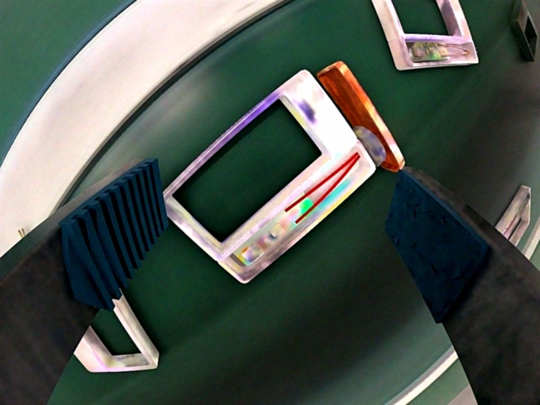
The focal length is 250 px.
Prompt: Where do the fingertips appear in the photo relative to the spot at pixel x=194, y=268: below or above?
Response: Above

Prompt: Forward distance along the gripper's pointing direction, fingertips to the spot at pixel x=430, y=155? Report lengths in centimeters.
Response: Approximately 7.6 centimeters

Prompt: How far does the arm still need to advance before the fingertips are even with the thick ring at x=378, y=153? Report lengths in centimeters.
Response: Approximately 3.7 centimeters

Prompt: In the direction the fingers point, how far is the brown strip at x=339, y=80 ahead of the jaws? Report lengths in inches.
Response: Approximately 2.0 inches

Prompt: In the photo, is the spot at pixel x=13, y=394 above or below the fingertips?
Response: Below

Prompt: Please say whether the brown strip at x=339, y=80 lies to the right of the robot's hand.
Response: Yes

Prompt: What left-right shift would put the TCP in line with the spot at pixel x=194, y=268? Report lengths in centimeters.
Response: Left by 4.2 centimeters

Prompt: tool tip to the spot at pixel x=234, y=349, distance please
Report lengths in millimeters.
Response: Approximately 123 millimeters

